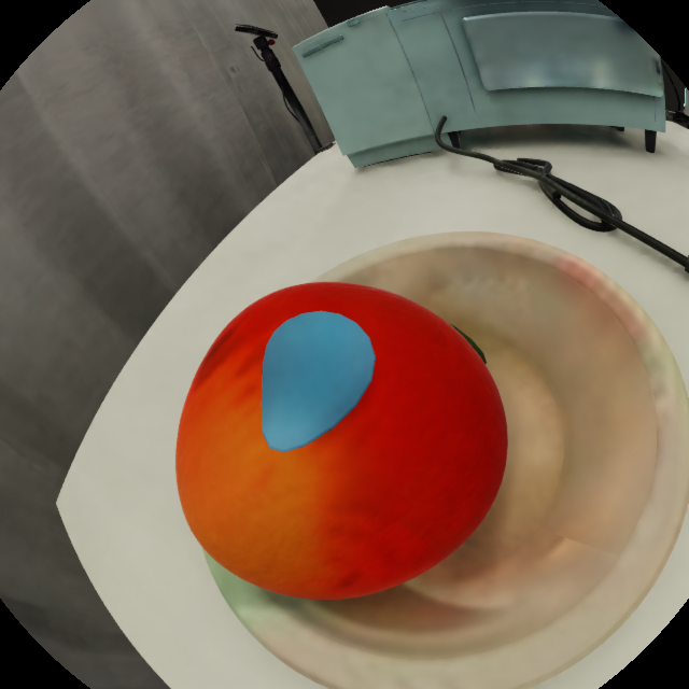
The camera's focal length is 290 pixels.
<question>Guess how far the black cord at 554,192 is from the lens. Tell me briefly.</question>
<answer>15.5 centimeters, roughly.</answer>
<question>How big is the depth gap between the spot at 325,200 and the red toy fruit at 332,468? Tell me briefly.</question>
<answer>Around 29.9 centimeters, I think.</answer>
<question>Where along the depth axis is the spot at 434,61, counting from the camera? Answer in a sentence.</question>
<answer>It's about 21.2 centimeters away.</answer>
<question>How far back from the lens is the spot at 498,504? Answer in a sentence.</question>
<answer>It's 7.8 centimeters away.</answer>
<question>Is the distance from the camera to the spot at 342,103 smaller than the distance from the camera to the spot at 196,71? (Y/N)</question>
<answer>Y</answer>
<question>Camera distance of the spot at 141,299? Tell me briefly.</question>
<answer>About 51.1 centimeters from the camera.</answer>
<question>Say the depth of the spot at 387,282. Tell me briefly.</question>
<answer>Around 12.4 centimeters.</answer>
